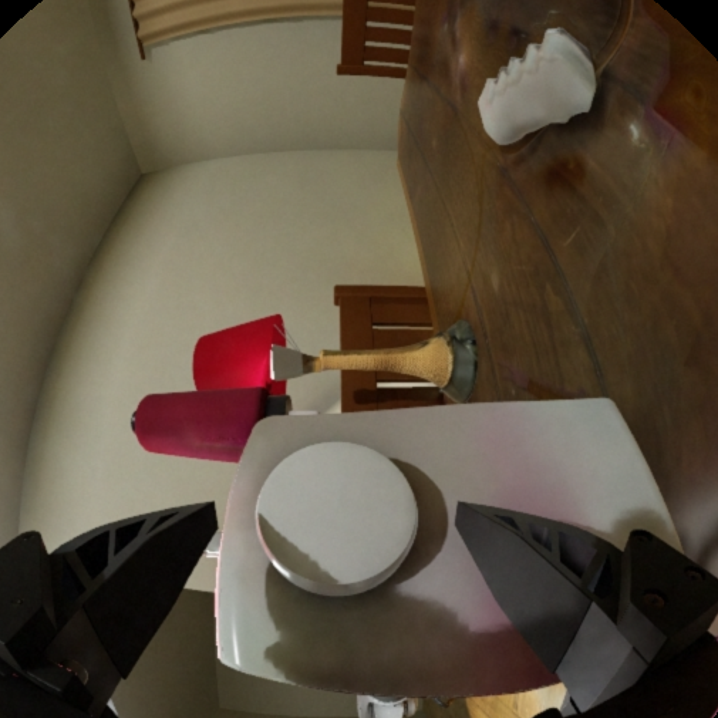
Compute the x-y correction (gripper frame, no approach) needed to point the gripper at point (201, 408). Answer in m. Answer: Left by 0.08 meters, then up by 0.03 meters.
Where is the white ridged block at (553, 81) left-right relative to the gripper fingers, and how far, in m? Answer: Right by 0.19 meters.
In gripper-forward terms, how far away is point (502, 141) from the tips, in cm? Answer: 21 centimeters.
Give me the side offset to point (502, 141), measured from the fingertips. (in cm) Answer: Right by 19 centimeters.
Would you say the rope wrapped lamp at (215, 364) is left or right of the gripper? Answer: Left.
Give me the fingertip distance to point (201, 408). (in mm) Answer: 128 millimeters.
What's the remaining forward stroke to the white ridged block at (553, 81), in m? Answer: 0.09 meters.
